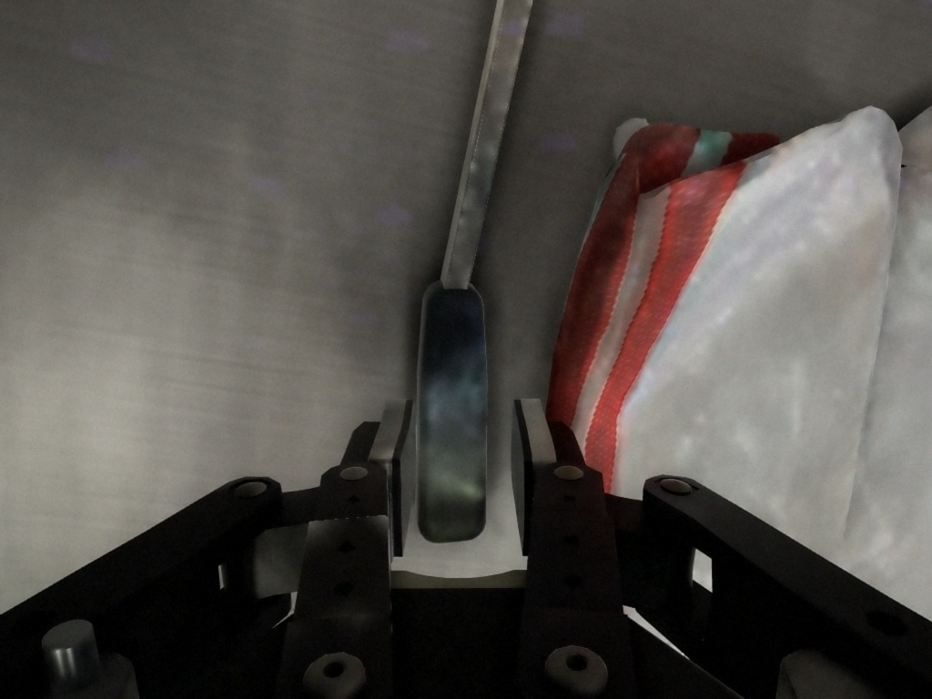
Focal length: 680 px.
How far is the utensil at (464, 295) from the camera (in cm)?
17.4
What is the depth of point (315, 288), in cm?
17.6
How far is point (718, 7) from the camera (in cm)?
17.0
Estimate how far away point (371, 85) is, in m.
0.163
